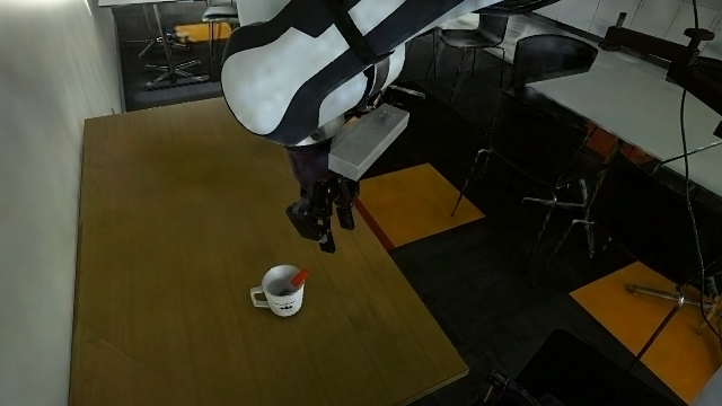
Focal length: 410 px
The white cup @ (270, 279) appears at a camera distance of 38 inches.
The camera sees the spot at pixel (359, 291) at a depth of 41 inches.
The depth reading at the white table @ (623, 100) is 78 inches.
